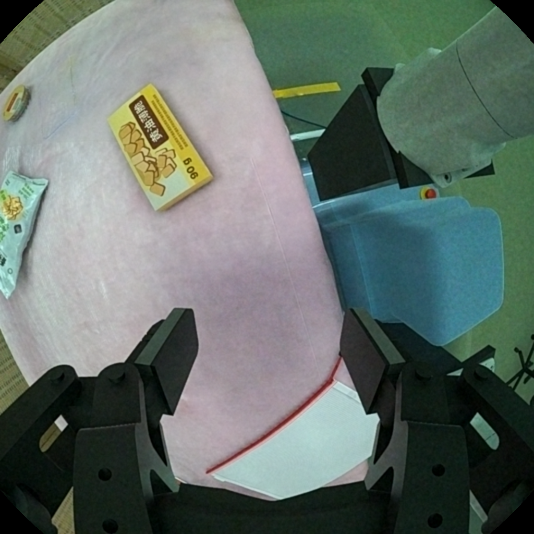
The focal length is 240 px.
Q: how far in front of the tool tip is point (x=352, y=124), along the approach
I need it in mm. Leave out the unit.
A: 282
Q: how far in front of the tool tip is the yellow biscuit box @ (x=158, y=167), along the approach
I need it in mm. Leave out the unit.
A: 177
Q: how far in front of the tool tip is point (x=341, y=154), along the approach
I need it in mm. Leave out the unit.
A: 357
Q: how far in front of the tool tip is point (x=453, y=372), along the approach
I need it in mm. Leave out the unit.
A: 154
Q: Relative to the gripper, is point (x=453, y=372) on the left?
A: No
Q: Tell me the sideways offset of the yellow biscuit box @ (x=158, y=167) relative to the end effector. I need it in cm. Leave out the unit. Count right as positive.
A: -12.3
